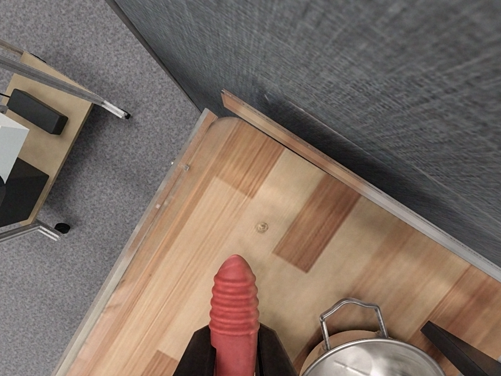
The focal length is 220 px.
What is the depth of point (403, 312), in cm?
16.2
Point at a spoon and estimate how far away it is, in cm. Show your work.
Position in the image: (235, 350)
Endpoints: (209, 315), (259, 315)
Size in pixels = 259 - 209 = 50 px
Physical size ≈ 2.3 cm
Depth = focal length * physical size / size in pixels = 220 * 2.3 / 50 = 10.1 cm
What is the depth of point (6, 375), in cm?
86.0
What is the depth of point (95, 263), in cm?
79.7
